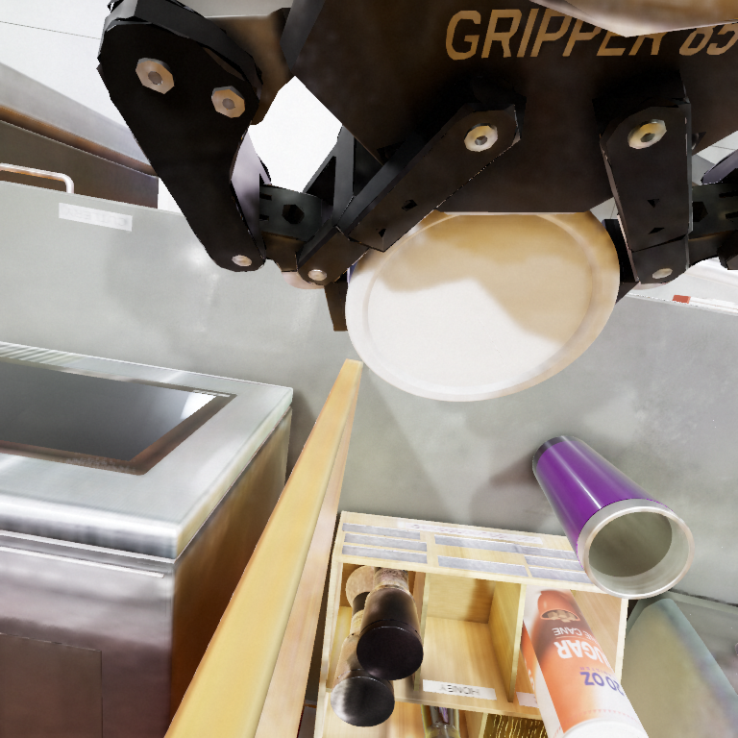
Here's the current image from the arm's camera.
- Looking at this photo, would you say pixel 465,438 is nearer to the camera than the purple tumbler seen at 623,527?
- no
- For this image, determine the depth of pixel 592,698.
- 35.4 cm from the camera.
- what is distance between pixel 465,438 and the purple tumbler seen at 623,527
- Somewhere around 16.8 cm.
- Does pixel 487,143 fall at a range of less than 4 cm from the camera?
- no
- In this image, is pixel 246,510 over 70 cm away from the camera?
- no
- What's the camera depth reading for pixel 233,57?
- Pixel 233,57 sits about 6.0 cm away.
